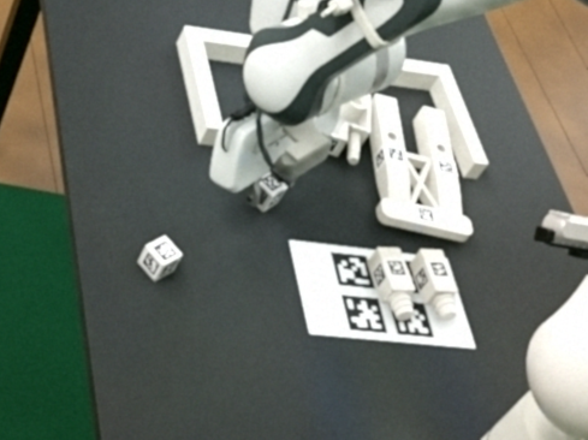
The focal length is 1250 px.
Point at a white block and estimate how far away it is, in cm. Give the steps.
Pixel: (433, 280)
Endpoints: (421, 249), (449, 319)
Size in pixels = √((449 - 421)² + (319 - 249)²) = 75 px
Real size ≈ 8.9 cm
Distance = focal length × real size / size in pixels = 1250 × 8.9 / 75 = 148.3 cm
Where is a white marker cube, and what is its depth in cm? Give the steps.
Pixel: (165, 254)
Endpoints: (145, 270), (174, 245)
Size in pixels = √((174 - 145)² + (270 - 245)²) = 38 px
Real size ≈ 4.0 cm
Distance = focal length × real size / size in pixels = 1250 × 4.0 / 38 = 131.6 cm
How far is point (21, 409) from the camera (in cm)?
201.6
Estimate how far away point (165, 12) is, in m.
1.637
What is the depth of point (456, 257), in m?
1.522
